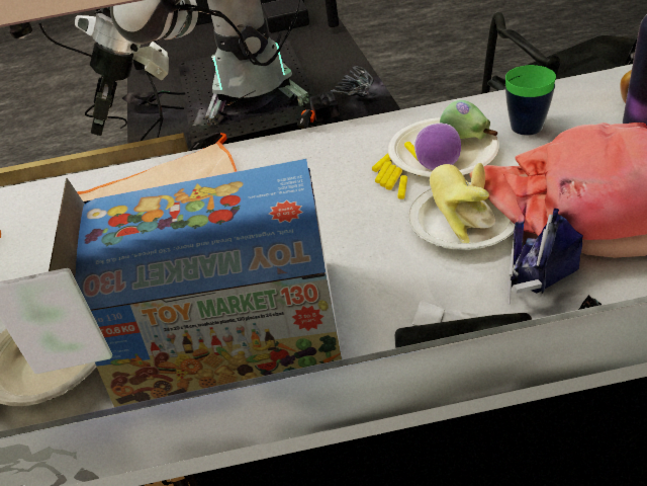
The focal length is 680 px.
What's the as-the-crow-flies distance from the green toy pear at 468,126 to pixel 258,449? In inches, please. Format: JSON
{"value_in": 24.6}
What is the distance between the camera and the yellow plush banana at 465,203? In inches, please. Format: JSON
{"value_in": 38.0}
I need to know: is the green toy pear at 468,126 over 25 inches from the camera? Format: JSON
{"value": true}
